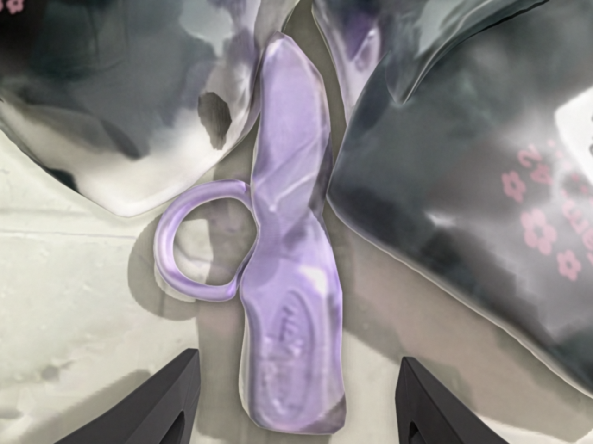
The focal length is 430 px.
The 3D distance between pixel (x=547, y=191) and pixel (x=114, y=162) comes to 0.128 m.
The estimated depth of the purple thread snips @ (x=283, y=300) from the camera is 0.111 m.
From the lens, pixel (x=313, y=330) is about 0.109 m away.
Between pixel (x=114, y=162) and pixel (x=547, y=191), the one closer to the camera is pixel (x=547, y=191).
